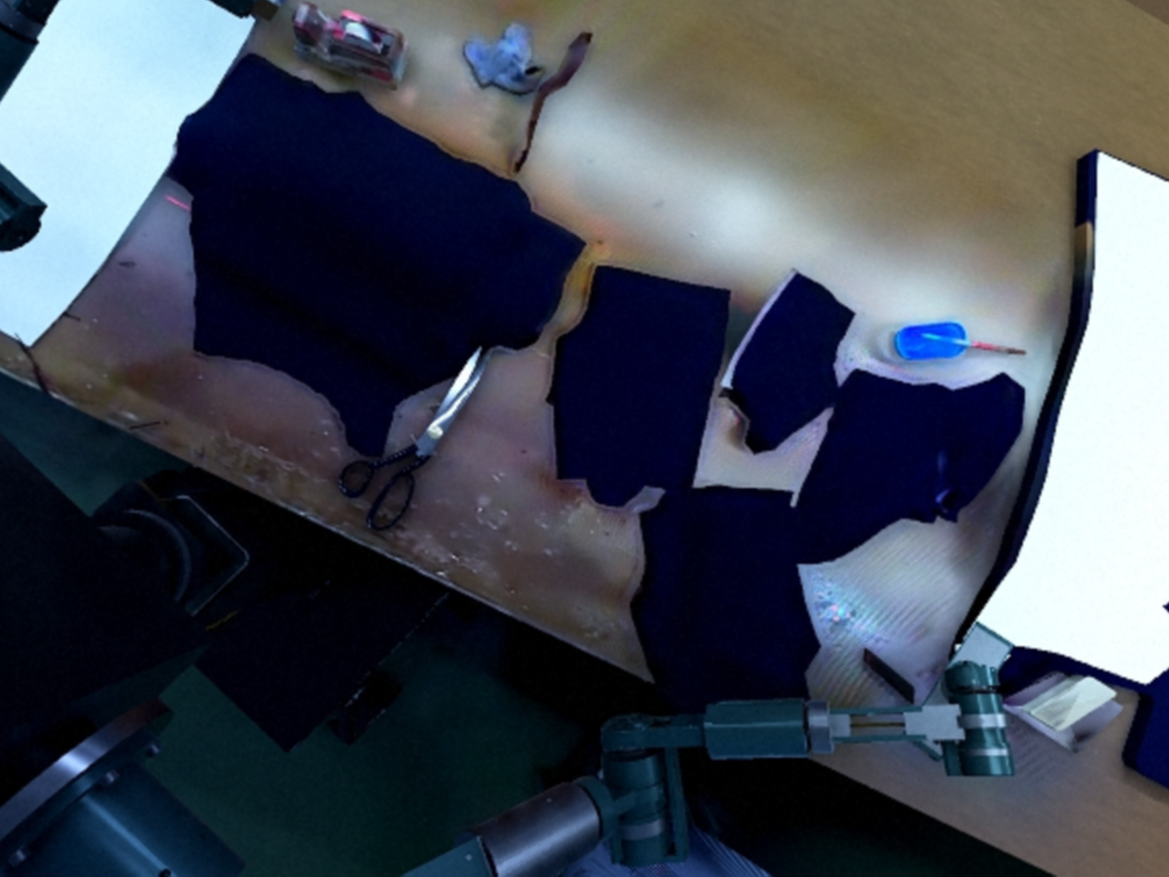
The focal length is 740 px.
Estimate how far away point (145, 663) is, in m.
0.589
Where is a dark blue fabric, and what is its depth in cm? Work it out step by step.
Location: (385, 287)
Edges: (176, 154), (489, 349)
Apparent size = √((489 − 176)² + (349 − 154)²) = 369 px
Real size ≈ 49.5 cm
Distance from the camera = focal length × real size ÷ apparent size = 740 × 49.5 ÷ 369 = 99.3 cm
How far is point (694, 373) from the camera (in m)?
1.077
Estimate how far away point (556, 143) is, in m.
1.082
